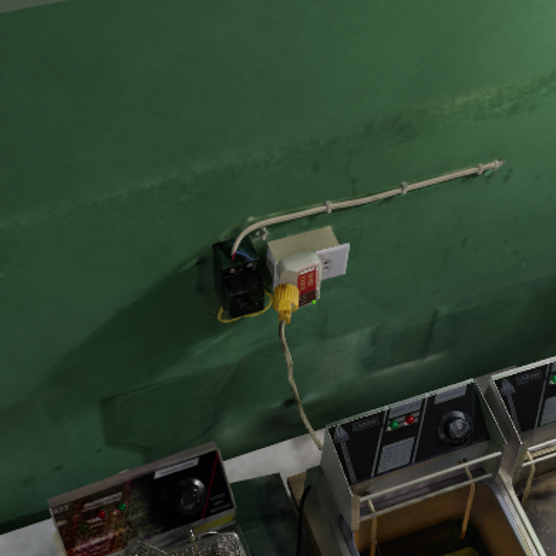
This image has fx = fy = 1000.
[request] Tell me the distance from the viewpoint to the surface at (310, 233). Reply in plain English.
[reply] Along the camera's viewing axis, the surface at (310, 233) is 1.47 m out.
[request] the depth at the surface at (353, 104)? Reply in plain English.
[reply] The distance between the lens and the surface at (353, 104) is 1.29 m.
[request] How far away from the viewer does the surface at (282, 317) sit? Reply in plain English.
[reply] The surface at (282, 317) is at a depth of 1.40 m.
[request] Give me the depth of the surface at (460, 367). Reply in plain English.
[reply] By my estimate, the surface at (460, 367) is 2.02 m from the camera.
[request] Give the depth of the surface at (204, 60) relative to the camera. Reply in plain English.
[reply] The z-distance from the camera to the surface at (204, 60) is 1.15 m.
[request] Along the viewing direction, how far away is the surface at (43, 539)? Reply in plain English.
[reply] The z-distance from the camera to the surface at (43, 539) is 1.81 m.
